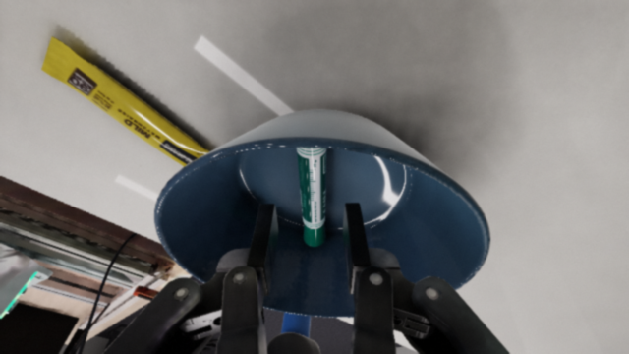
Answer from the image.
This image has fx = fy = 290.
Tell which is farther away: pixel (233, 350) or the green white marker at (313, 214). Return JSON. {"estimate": "green white marker at (313, 214)"}
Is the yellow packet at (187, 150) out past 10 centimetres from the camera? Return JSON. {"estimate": true}
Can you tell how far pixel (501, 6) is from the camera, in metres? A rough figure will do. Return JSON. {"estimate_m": 0.12}
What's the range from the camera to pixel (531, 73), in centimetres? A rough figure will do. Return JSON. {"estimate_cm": 14}
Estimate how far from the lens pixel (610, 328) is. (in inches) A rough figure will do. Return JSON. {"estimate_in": 15}
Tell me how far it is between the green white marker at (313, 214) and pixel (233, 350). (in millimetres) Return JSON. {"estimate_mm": 125}
